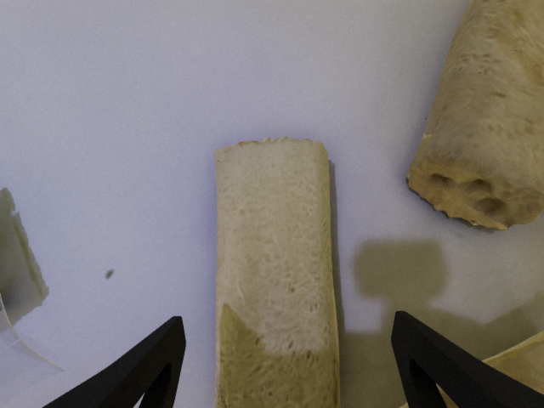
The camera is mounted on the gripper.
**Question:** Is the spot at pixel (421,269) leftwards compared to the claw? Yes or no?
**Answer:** No.

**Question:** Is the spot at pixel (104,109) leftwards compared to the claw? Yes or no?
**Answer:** Yes.

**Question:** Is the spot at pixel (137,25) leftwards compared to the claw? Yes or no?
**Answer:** Yes.

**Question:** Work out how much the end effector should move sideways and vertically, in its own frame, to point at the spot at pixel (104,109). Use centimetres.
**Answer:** The gripper should go 11.5 cm to the left and 6.3 cm up.

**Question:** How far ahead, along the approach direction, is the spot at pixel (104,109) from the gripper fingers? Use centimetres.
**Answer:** Around 12.0 cm to go.

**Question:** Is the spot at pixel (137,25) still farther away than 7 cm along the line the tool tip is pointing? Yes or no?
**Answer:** Yes.

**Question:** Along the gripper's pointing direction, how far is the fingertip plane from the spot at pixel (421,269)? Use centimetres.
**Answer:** 7.2 cm from the fingertips.

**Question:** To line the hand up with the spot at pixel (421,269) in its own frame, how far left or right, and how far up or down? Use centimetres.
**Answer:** Aligning the claw with the spot at pixel (421,269) in the gripper's frame takes 8.3 cm to the right and 2.4 cm down.

